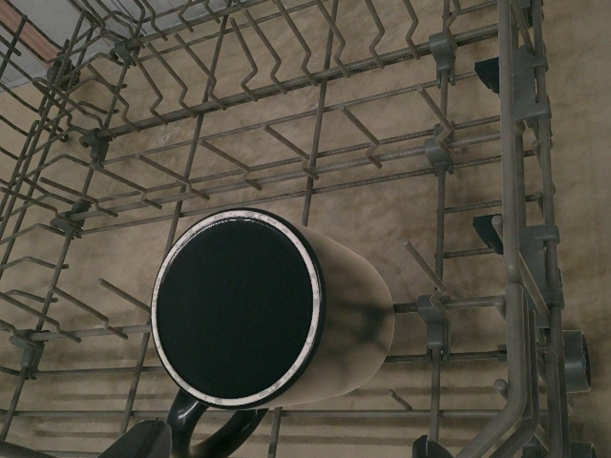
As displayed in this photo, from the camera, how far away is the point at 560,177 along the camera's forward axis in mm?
396

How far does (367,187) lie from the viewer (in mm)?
461

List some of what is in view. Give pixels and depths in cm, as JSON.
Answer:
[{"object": "black cup", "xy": [267, 329], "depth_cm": 26.5}, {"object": "grey wire dish rack", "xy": [521, 261], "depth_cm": 24.0}]

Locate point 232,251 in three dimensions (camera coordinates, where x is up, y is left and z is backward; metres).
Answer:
(-0.009, 0.030, -0.278)

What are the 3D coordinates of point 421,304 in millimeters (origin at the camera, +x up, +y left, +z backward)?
(-38, -58, -338)

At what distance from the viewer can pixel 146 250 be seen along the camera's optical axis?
535 millimetres

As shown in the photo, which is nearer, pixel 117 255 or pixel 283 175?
pixel 283 175

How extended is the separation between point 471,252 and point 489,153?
9.5 centimetres

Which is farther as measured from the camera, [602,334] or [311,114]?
[311,114]

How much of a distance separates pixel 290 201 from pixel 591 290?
0.705 ft

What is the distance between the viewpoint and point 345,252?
306mm

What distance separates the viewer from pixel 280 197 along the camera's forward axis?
1.463ft

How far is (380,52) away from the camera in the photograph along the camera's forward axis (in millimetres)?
522

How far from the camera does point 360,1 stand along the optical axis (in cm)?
56.5

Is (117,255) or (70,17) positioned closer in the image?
(117,255)

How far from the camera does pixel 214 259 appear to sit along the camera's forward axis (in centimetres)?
28.1

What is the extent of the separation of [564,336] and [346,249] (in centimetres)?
11.0

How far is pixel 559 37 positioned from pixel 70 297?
1.156 ft
